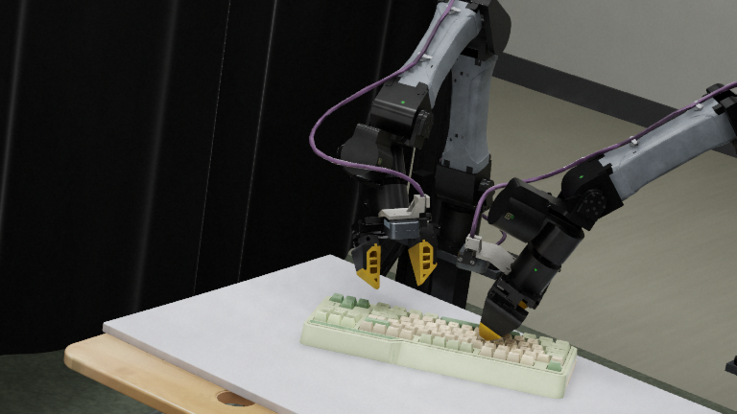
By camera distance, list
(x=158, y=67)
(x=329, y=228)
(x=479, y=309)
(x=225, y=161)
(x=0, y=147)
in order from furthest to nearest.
(x=479, y=309), (x=329, y=228), (x=225, y=161), (x=158, y=67), (x=0, y=147)

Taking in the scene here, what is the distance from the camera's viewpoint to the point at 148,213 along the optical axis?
4329 mm

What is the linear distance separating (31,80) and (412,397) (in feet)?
3.90

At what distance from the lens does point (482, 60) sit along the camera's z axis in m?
3.47

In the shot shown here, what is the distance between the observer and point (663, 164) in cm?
315.5

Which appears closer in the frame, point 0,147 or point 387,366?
point 387,366

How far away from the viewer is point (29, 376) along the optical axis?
4.54 metres

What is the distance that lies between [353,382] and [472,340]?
201 mm

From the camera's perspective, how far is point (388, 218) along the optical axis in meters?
3.22

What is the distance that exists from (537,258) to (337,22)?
148.3cm

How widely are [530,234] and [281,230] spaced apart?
156.8 cm

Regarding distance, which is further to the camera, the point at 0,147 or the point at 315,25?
the point at 315,25

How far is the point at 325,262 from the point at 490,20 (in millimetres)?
451

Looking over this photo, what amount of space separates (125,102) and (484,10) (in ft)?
3.13

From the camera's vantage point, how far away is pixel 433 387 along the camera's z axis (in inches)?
123.19

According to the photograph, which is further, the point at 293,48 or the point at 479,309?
the point at 479,309

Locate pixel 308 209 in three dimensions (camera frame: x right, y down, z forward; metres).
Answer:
(-0.122, 0.005, 4.696)

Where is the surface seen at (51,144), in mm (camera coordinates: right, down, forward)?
(-553, -110, 4045)

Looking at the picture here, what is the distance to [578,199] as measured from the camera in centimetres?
314.1

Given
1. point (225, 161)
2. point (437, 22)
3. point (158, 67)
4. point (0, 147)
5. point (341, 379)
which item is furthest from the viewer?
point (225, 161)

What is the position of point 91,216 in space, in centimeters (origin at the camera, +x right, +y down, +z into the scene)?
(-49.6, 1.6, 415.7)

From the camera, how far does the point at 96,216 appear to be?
4.17 m

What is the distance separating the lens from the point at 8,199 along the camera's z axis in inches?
158.64
